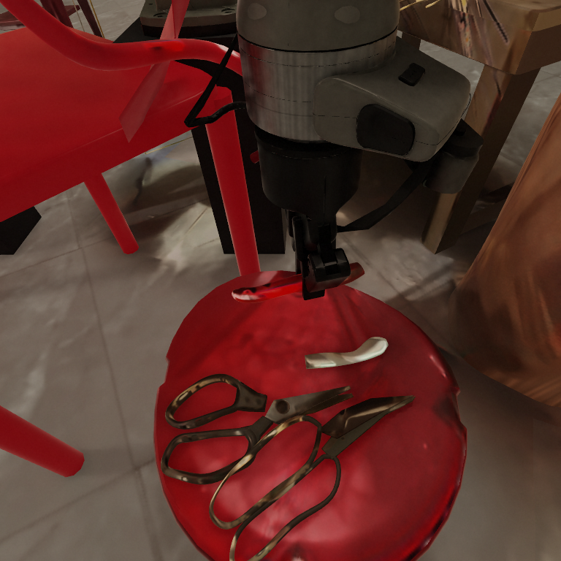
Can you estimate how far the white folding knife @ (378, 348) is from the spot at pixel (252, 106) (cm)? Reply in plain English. I get 30.1 cm.
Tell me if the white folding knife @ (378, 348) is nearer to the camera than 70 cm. yes
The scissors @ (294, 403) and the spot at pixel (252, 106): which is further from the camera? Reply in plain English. The scissors @ (294, 403) is more distant.
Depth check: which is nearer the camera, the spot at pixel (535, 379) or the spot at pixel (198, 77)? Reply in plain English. Looks like the spot at pixel (198, 77).
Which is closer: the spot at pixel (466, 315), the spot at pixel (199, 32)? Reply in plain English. The spot at pixel (199, 32).
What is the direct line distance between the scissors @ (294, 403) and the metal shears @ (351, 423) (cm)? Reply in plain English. 6.2 cm or so.
